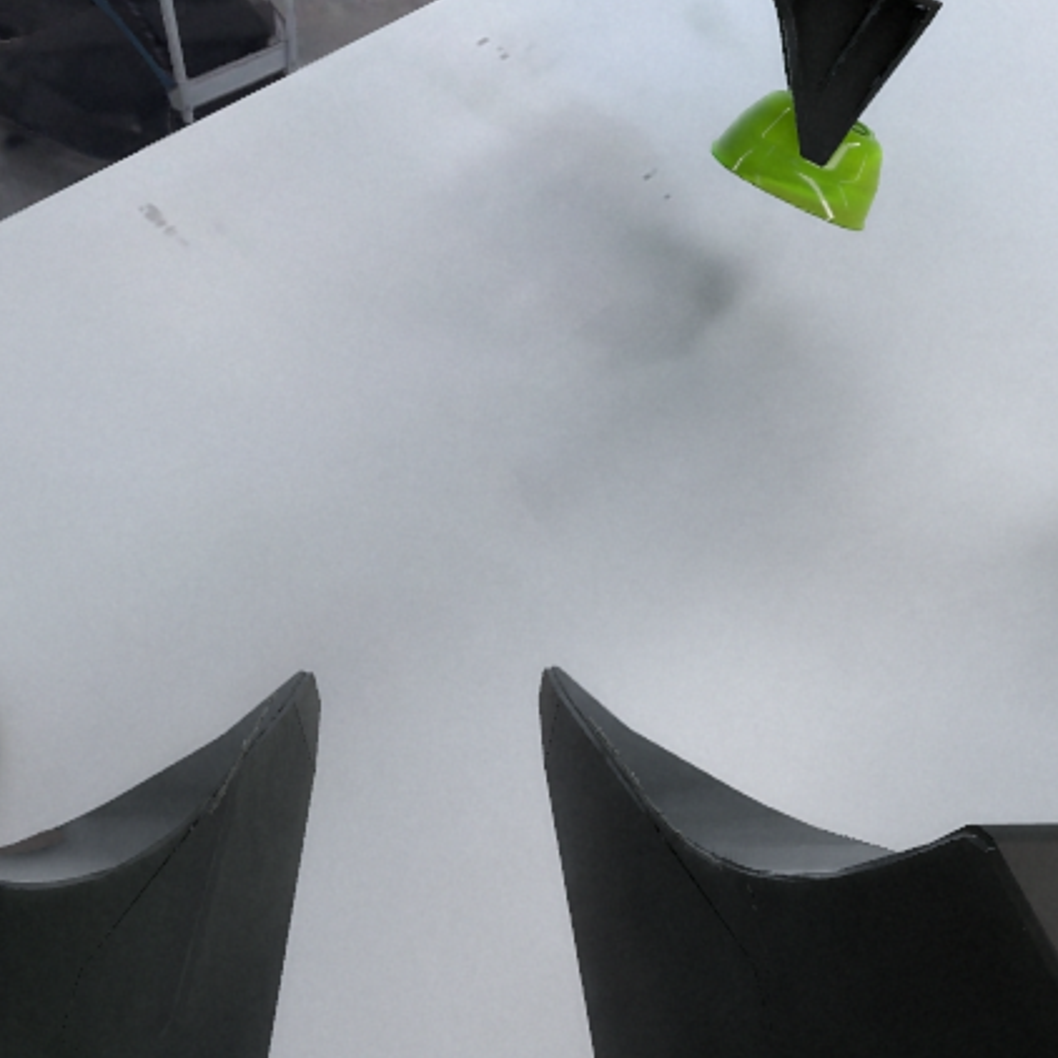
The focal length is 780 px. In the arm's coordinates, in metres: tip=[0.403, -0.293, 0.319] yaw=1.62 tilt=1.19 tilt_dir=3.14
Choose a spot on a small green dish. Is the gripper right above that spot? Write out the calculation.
Small green dish: pixel (753, 156)
Spot straight below the gripper: (374, 779)
Offset right in the image ≈ 0.189 m
Offset up in the image ≈ 0.305 m
Image right, in the arm's axes = (cos(yaw), sin(yaw)) = (cos(1.62), sin(1.62)) = (-0.049, 0.999)
Image up, in the arm's axes = (-sin(yaw), cos(yaw)) = (-0.999, -0.049)
Move = offset right · image right + offset up · image up = 0.189 · (-0.049, 0.999) + 0.305 · (-0.999, -0.049) = (-0.314, 0.174) m
New position = tip + move = (0.403, -0.293) + (-0.314, 0.174) = (0.089, -0.119) m
Length of the move = √((-0.314)² + 0.174²) = 0.359 m
Lined up (within 0.02 m)? 0.359 ≥ 0.02, so no
